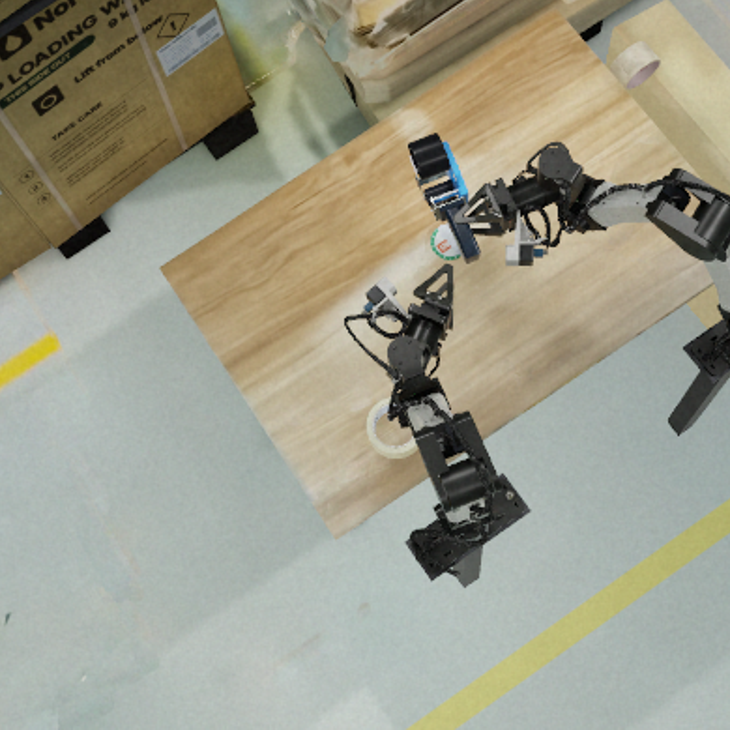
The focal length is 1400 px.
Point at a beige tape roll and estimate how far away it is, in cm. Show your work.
Position in the image: (631, 72)
Edge pixels: (618, 80), (652, 50)
Apparent span = √((652 - 618)² + (80 - 50)²) = 45 px
Physical span ≈ 8.1 cm
Distance = focal length · physical span / apparent span = 1400 · 8.1 / 45 = 252.0 cm
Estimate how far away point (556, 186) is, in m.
2.317
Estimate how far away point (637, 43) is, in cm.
260.7
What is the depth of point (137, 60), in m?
2.938
